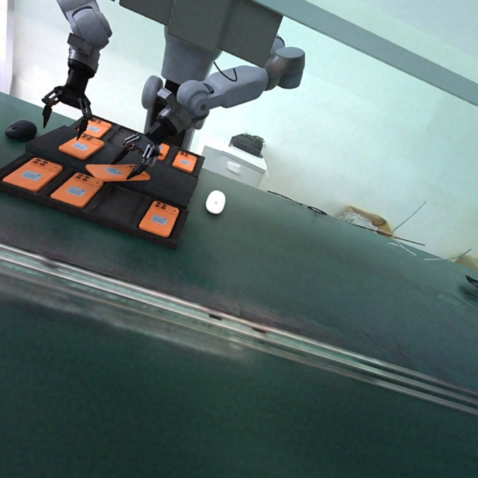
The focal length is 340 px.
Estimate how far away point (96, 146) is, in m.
1.074
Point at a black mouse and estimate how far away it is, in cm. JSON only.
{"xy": [23, 127], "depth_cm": 102.0}
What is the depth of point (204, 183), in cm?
126.1
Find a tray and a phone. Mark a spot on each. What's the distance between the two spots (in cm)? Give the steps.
Tray: pixel (112, 204), depth ≈ 89.4 cm
Phone: pixel (115, 170), depth ≈ 92.7 cm
Difference across the image ≈ 9.7 cm
Depth difference = 92.7 - 89.4 = 3.3 cm
Straight-line distance = sqrt(difference across the image^2 + depth difference^2) = sqrt(9.7^2 + 3.3^2) = 10.2 cm
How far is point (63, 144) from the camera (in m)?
1.001
